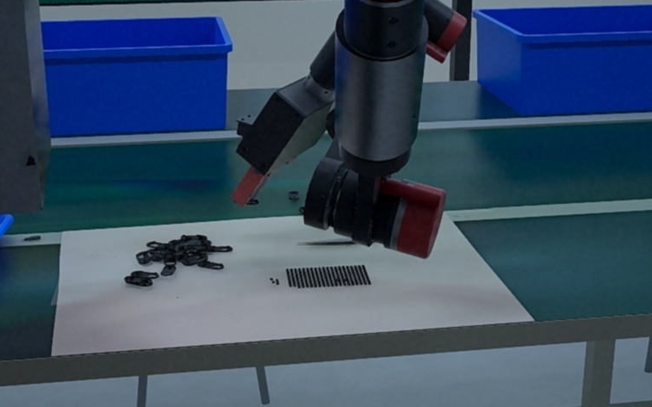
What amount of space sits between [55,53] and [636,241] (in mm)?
934

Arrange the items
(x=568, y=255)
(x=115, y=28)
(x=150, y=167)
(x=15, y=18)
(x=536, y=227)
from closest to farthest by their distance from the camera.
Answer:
1. (x=15, y=18)
2. (x=568, y=255)
3. (x=536, y=227)
4. (x=150, y=167)
5. (x=115, y=28)

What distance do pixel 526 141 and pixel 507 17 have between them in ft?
1.477

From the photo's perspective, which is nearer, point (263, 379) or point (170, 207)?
point (170, 207)

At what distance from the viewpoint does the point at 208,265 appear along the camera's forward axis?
120.7 cm

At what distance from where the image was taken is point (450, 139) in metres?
1.727

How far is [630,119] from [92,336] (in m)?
1.120

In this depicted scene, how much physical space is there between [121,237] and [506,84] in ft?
2.895

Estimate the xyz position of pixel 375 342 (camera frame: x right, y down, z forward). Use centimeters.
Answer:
(4.9, 13.6, 104.9)

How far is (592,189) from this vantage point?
148.3cm

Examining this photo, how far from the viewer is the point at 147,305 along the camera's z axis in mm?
1108

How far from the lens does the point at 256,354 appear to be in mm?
1033

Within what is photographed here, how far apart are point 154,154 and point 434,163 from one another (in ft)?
1.406

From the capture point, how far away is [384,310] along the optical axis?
1.096 m

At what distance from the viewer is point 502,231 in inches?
51.80

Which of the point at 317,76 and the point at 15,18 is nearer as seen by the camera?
the point at 15,18

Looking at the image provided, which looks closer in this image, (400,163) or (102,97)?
(400,163)

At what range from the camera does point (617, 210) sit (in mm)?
1386

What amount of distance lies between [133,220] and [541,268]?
1.696ft

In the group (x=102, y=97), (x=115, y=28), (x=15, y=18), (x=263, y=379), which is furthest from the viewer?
(x=263, y=379)

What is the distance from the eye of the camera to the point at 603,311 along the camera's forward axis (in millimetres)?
1095

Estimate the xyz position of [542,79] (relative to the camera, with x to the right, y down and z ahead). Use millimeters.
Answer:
(370, -212, 1839)

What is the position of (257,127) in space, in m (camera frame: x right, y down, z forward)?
(-0.074, -0.082, 1.155)
